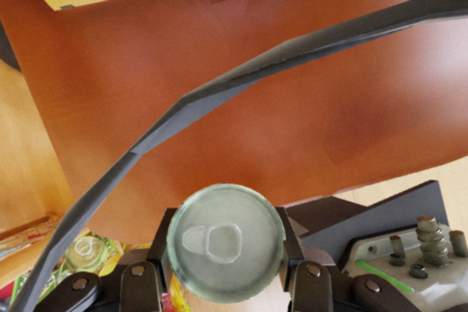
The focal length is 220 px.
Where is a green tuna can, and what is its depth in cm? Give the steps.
Position in the image: (232, 247)
Edges: (183, 286), (268, 201)
Size in the image = √((268 - 183)² + (286 - 201)²) = 120 px
Actual size ≈ 5.3 cm
Distance from the camera = focal length · actual size / size in the image = 220 · 5.3 / 120 = 9.7 cm
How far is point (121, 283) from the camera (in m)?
0.076
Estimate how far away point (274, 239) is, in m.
0.101
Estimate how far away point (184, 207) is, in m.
0.098
